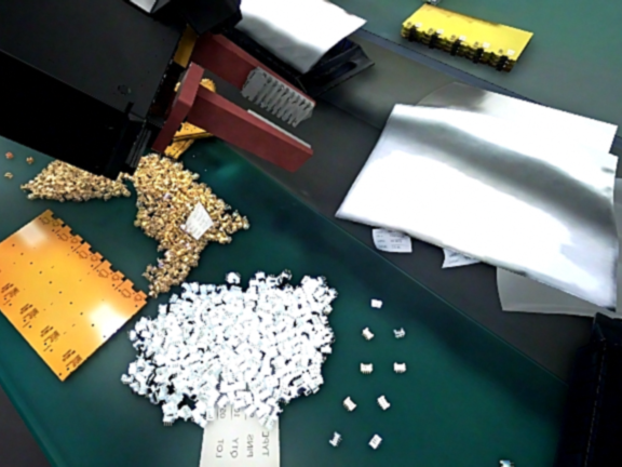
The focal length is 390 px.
[request] How far away from the viewer does the spot at pixel (276,192) sit? Roughly is fine.
[reply] Maybe 0.51 m.
[request] How far away from the viewer does the large white bag at (432,168) sit? Roughly is fine.
[reply] Maybe 0.54 m.
[request] How far away from the viewer does the yellow circuit board at (49,303) sit? Roughly is fine.
[reply] Maybe 0.41 m.
[request] How far away from the viewer does the spot at pixel (375,189) sit? Roughly is fine.
[reply] Maybe 0.51 m.
